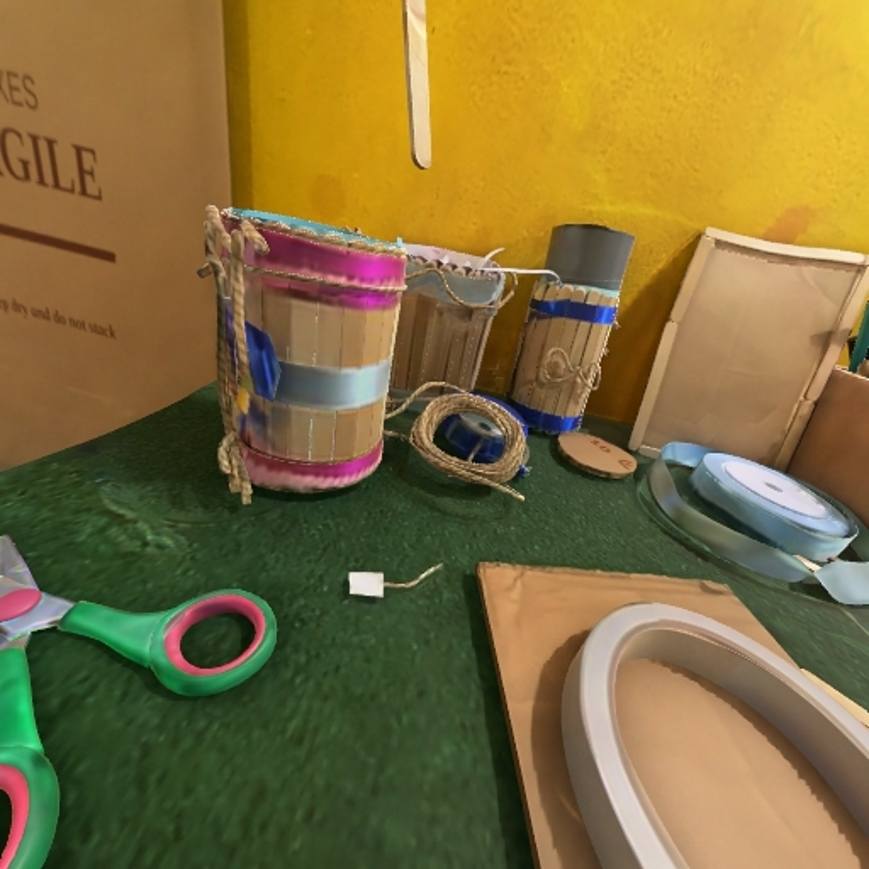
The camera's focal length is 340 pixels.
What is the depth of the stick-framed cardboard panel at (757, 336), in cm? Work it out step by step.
Real size ≈ 17.1 cm
Edge pixels: (722, 451), (787, 244)
Size in pixels = sqrt((787 - 722)^2 + (451 - 244)^2) = 217 px
Depth = focal length * real size / size in pixels = 340 * 17.1 / 217 = 26.8 cm
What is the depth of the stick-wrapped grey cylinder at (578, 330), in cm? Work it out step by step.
Real size ≈ 6.6 cm
Edge pixels: (526, 315), (607, 339)
Size in pixels = sqrt((607 - 526)^2 + (339 - 315)^2) = 84 px
Depth = focal length * real size / size in pixels = 340 * 6.6 / 84 = 26.7 cm
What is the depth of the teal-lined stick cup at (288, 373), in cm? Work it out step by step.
Real size ≈ 12.1 cm
Edge pixels: (273, 490), (309, 221)
Size in pixels = sqrt((309 - 273)^2 + (490 - 221)^2) = 271 px
Depth = focal length * real size / size in pixels = 340 * 12.1 / 271 = 15.2 cm
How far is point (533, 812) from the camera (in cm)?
8.9
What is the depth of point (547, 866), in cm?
8.1
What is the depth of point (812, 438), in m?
0.28
